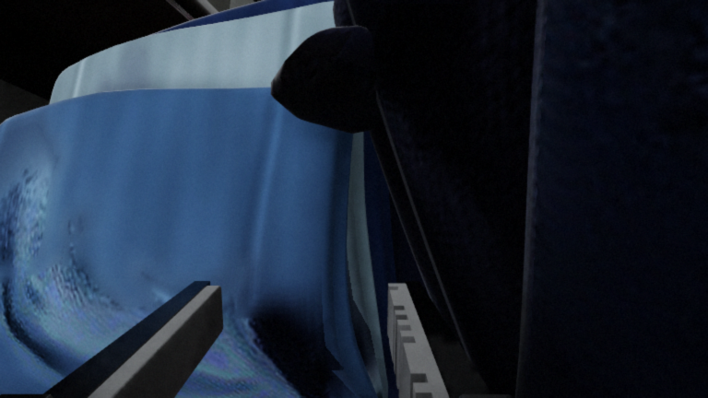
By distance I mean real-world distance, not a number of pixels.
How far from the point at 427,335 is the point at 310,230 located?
0.237 ft

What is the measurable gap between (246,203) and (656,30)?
0.404 ft

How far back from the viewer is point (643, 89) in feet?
0.199

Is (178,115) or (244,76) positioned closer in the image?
(178,115)

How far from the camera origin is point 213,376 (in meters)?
0.135

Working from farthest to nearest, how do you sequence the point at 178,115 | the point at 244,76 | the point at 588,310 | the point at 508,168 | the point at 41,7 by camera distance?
1. the point at 41,7
2. the point at 244,76
3. the point at 178,115
4. the point at 508,168
5. the point at 588,310

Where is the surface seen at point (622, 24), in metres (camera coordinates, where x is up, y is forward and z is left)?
(0.029, 0.062, -0.045)

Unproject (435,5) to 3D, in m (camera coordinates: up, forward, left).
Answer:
(0.054, 0.104, -0.023)

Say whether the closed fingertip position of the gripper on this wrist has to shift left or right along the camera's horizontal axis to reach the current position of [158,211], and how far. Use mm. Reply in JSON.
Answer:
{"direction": "left", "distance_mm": 64}

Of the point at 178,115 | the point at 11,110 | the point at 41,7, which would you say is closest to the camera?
the point at 178,115

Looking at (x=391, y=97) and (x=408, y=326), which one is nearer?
(x=408, y=326)

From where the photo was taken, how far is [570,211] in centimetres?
6.5

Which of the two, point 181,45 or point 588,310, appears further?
point 181,45

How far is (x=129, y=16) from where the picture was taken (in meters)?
0.998

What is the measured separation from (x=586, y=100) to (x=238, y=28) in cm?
17.9

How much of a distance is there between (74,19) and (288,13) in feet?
3.818

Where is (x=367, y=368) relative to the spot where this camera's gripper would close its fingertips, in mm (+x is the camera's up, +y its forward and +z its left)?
(-42, 61, -16)

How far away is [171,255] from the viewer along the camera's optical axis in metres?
0.137

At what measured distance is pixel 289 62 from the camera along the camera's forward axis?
105mm

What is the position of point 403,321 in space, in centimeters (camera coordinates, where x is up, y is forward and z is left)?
(-2.2, 6.6, -0.9)

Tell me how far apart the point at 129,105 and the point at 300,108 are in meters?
0.087

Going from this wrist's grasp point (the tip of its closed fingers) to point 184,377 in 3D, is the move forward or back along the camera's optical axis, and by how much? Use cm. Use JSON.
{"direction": "back", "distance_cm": 1.9}

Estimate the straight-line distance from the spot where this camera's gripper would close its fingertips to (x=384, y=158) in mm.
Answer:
62

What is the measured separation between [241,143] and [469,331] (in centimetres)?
11.0

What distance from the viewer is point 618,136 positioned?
0.061 metres

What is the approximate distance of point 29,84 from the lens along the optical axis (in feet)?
4.285

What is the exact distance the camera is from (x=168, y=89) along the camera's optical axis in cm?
16.2
